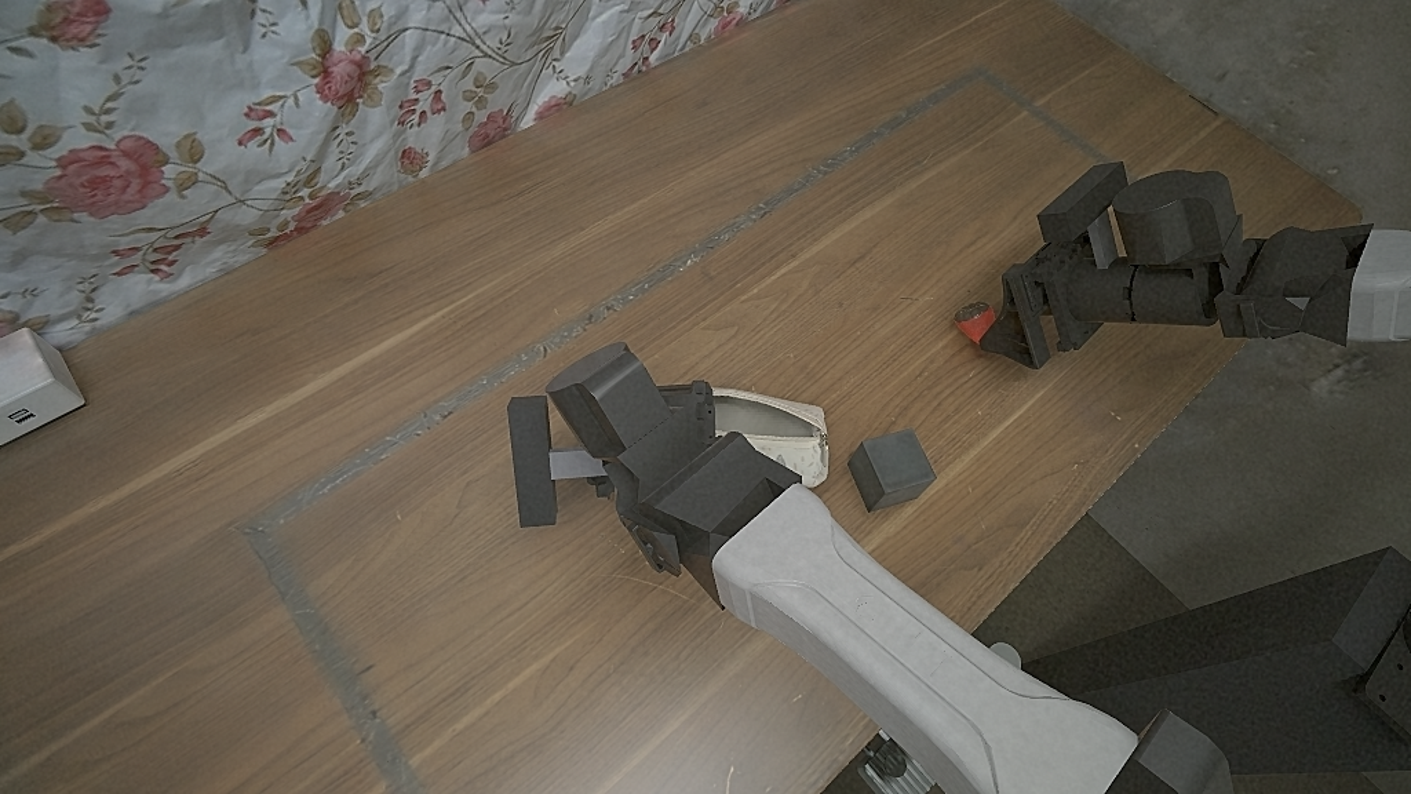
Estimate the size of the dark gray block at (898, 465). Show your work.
True size ≈ 7.1 cm
Endpoints: (855, 484), (925, 454)
Apparent size = sqrt((925 - 855)^2 + (484 - 454)^2) = 76 px
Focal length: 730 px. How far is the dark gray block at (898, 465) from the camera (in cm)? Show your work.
Depth = focal length * true size / apparent size = 730 * 7.1 / 76 = 68.2 cm
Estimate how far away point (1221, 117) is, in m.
1.016
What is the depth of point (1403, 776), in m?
1.370
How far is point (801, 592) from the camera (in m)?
0.337
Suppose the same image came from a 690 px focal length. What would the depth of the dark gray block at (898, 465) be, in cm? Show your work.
Depth = focal length * true size / apparent size = 690 * 7.1 / 76 = 64.5 cm
